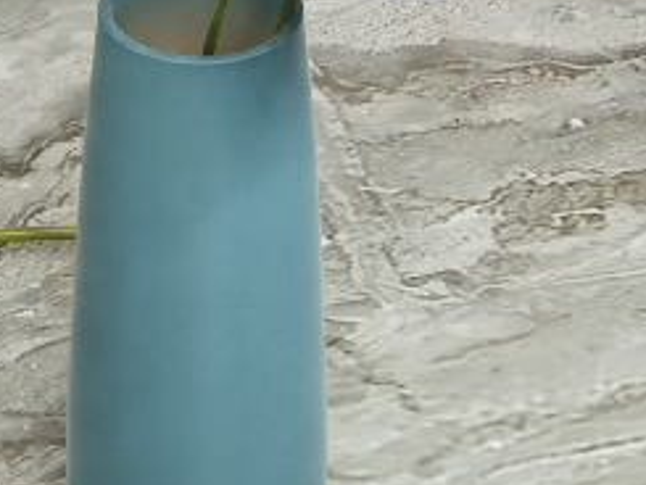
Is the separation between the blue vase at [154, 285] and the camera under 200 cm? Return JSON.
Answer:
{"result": true}
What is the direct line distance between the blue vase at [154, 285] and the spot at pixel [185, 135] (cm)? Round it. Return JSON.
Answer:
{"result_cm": 6}
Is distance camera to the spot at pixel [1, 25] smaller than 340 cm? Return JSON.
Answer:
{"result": true}
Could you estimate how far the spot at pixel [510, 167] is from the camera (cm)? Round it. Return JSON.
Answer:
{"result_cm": 137}
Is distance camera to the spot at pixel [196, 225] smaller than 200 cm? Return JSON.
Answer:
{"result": true}
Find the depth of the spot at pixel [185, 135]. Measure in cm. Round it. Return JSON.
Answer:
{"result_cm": 105}
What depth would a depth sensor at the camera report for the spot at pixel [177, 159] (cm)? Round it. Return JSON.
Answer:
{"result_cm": 105}
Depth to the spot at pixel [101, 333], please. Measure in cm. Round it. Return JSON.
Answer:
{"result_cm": 110}
